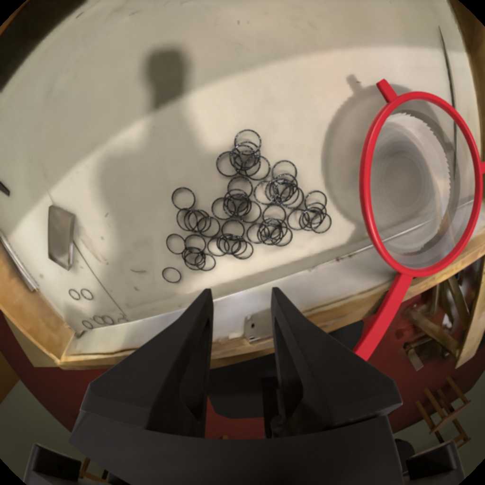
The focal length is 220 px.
the rectangular block depth value	6in.
Up/down (gripper camera) from the gripper axis to the rectangular block	Up.
remaining end effector advance to the red sieve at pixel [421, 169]	3in.
